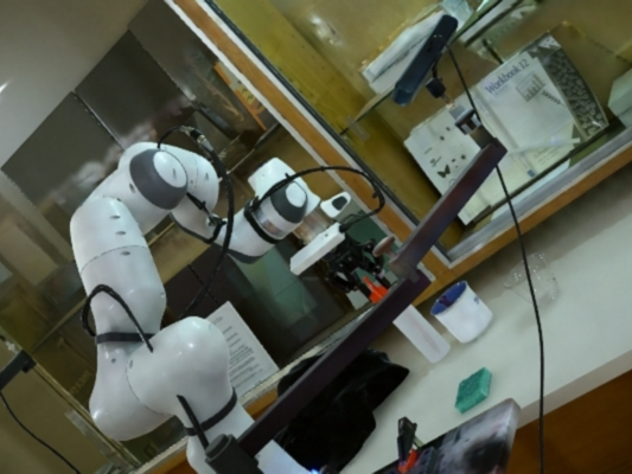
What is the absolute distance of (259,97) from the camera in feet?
7.205

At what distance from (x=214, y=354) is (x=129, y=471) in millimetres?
1591

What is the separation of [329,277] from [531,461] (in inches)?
38.32

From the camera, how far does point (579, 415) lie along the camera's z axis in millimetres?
2677

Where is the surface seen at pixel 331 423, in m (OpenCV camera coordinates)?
(0.032, 0.384, 2.194)

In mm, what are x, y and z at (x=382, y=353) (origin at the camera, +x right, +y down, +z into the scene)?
(144, 254, 2314)

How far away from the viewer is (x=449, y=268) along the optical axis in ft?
7.376

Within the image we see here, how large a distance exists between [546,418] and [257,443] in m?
1.648

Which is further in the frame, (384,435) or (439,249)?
(439,249)

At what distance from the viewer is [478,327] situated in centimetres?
211.5

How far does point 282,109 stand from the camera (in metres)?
2.192

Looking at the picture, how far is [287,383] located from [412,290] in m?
1.126

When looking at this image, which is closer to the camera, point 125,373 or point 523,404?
point 125,373

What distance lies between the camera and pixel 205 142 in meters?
1.648

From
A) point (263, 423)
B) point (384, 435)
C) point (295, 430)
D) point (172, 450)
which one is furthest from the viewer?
point (172, 450)

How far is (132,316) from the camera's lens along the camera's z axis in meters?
1.485

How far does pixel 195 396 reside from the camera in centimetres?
147.3
